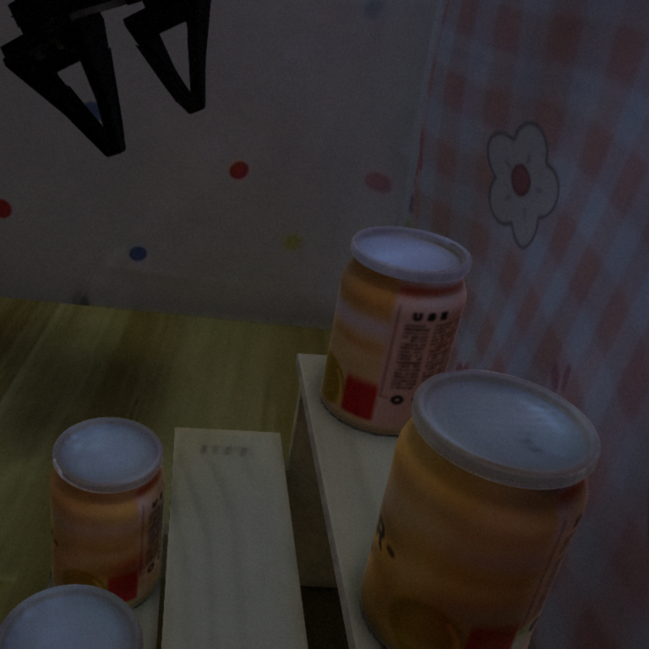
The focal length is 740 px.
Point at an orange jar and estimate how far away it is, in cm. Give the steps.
Position in the image: (373, 332)
Edge pixels: (368, 430), (418, 229)
Apparent size = sqrt((418 - 368)^2 + (430 - 229)^2) = 207 px
Actual size: about 11.0 cm
Depth = focal length * actual size / apparent size = 740 * 11.0 / 207 = 39.3 cm
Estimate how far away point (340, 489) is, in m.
0.349
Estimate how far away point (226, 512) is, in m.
0.417
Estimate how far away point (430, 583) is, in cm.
24.8
